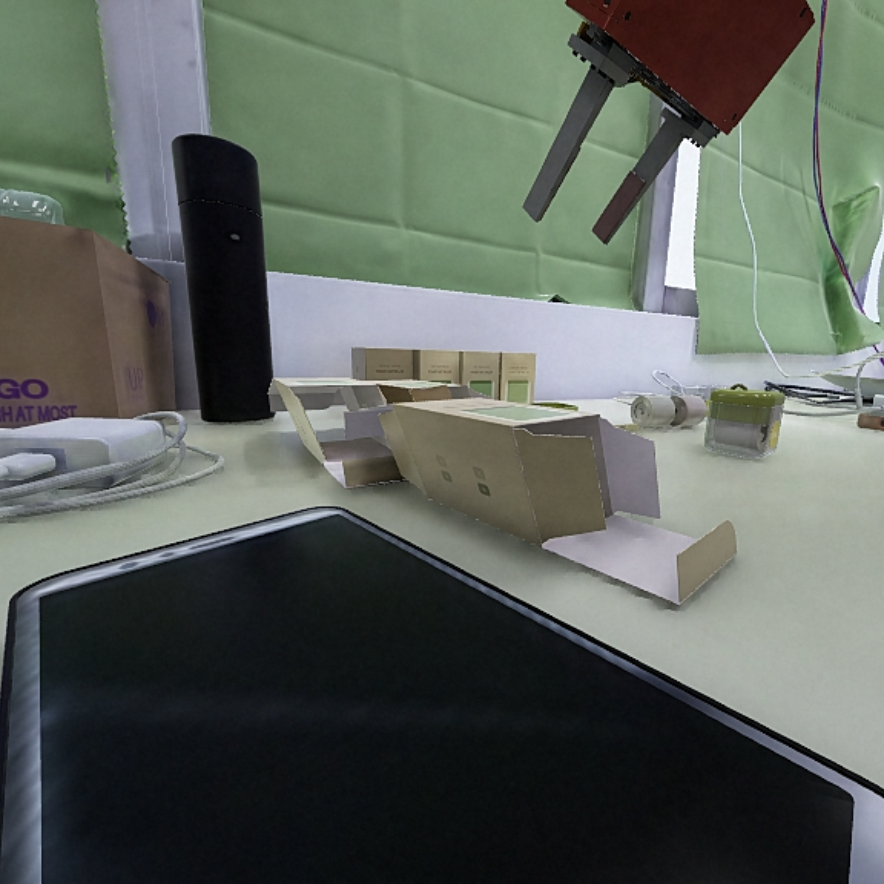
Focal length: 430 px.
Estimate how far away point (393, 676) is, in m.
0.071
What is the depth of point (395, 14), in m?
0.557
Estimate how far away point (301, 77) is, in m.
0.530
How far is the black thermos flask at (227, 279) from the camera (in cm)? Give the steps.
Physical size ≈ 17.2 cm
Endpoints: (219, 202), (242, 421)
Size in the image = √((242 - 219)² + (421 - 202)²) = 220 px
Depth = focal length × physical size / size in the image = 430 × 17.2 / 220 = 33.6 cm
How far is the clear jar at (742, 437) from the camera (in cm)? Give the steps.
Physical size ≈ 3.6 cm
Endpoints: (741, 457), (745, 405)
Size in the image = √((745 - 741)² + (457 - 405)²) = 52 px
Depth = focal length × physical size / size in the image = 430 × 3.6 / 52 = 29.8 cm
